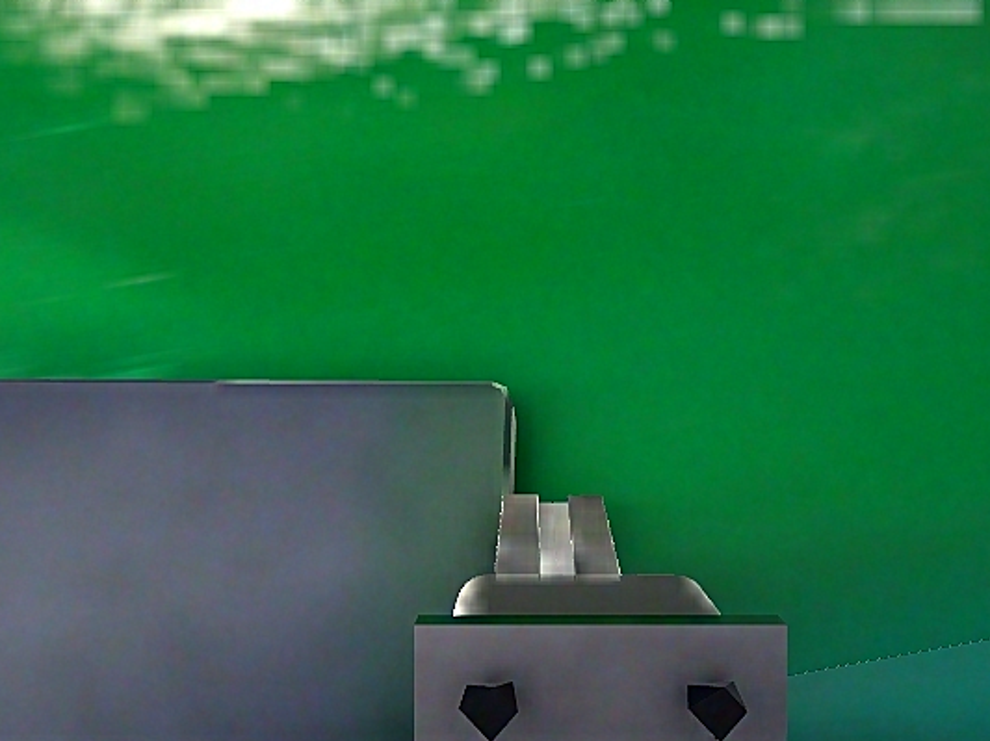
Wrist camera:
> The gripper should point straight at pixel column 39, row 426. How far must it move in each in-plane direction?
Just 11.5 centimeters left and 1.4 centimeters up.
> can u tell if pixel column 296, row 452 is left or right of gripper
Left, I think.
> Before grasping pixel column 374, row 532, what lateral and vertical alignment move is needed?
3.7 centimeters left and 0.0 centimeters up in the gripper frame.
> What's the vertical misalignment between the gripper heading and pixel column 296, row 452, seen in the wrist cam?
Around 1.2 centimeters up, I think.
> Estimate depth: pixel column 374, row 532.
Maybe 14.9 centimeters.
